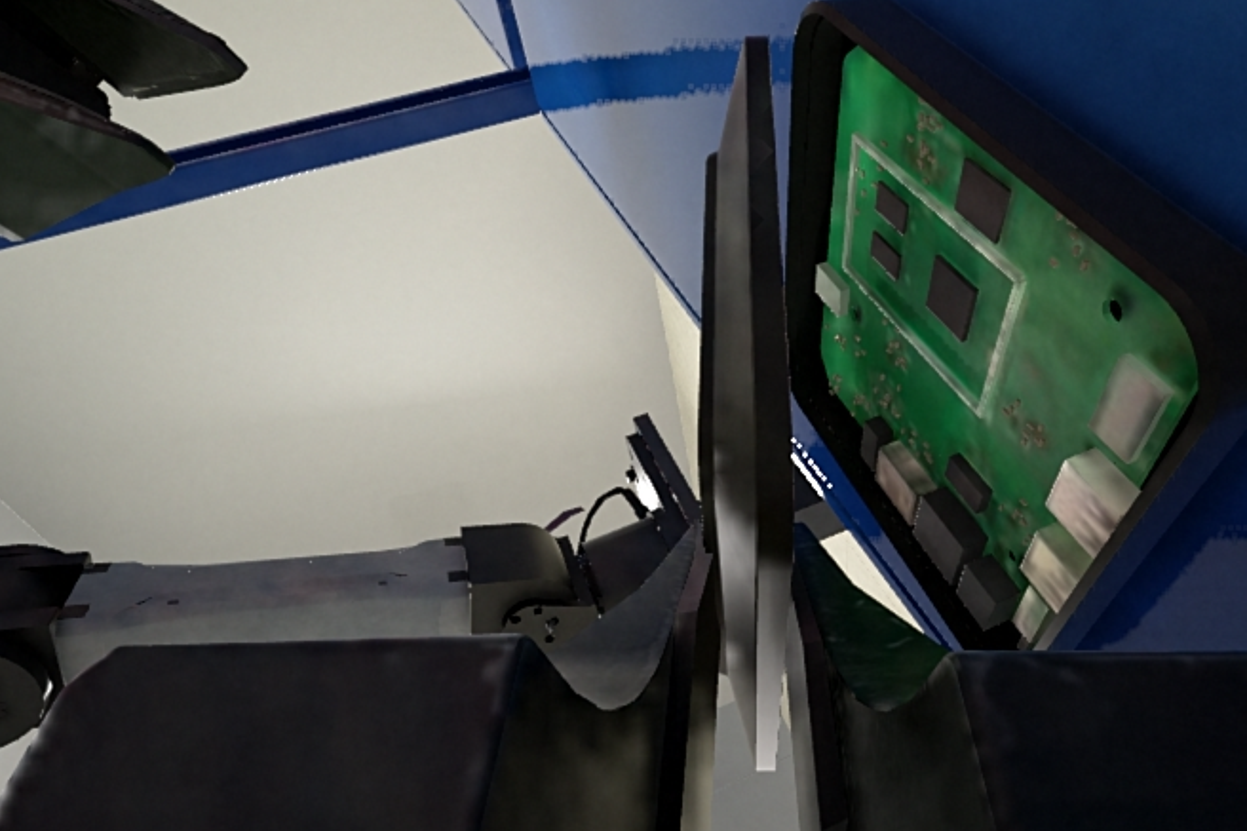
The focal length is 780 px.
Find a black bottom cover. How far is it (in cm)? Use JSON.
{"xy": [734, 341], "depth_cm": 10.3}
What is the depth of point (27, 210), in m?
0.249
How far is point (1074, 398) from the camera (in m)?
0.132
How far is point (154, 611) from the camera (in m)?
0.401
